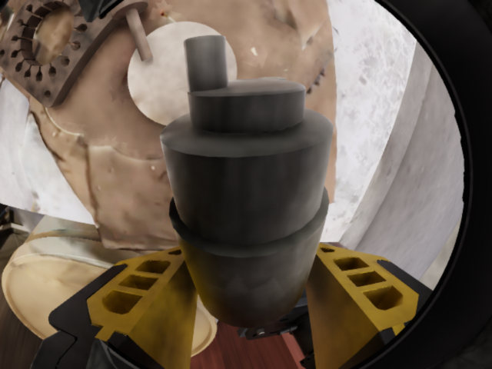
Prompt: Between the dark grey solenoid and the brown square metal stator, what's closest to the camera?
Response: the dark grey solenoid

Prompt: How wide do my fingers need to spread to hold the dark grey solenoid? I need it in meters. No need to be exact.
Response: 0.04 metres

